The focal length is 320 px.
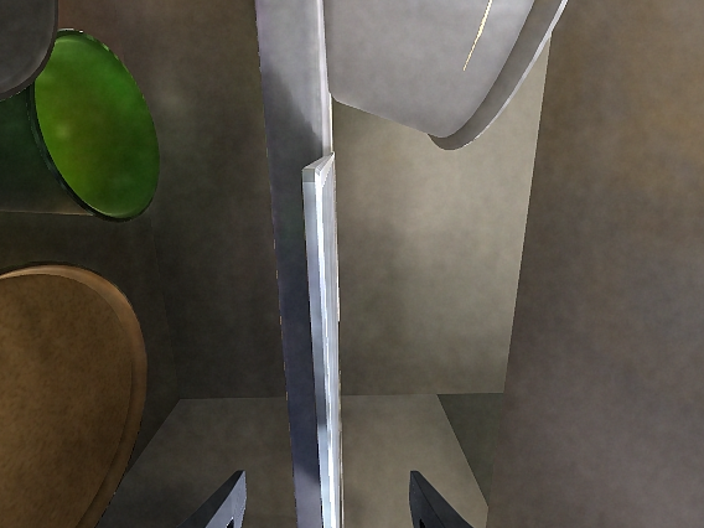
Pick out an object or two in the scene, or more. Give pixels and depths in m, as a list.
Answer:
- flat metal plate (331, 503): 0.111 m

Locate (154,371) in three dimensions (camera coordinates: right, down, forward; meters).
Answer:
(-0.879, 0.472, 1.395)

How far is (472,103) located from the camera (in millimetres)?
316

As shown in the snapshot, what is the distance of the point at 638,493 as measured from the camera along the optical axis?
46.7 centimetres

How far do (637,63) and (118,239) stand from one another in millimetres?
1463

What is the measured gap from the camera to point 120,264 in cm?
118.5

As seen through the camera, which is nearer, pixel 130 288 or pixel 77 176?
pixel 77 176

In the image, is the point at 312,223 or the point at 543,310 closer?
the point at 312,223

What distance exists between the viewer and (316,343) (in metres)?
0.090

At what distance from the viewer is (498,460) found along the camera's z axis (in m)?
0.866

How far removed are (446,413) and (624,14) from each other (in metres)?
1.495

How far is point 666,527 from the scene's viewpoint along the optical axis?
1.416 feet

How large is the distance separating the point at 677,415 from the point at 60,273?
3.262ft

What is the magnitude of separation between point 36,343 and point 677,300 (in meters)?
0.952

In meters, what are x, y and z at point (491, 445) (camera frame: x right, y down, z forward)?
(0.557, 0.733, 1.365)

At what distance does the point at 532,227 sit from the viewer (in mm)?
686

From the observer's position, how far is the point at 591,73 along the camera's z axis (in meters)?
0.518

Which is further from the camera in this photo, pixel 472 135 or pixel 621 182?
pixel 621 182
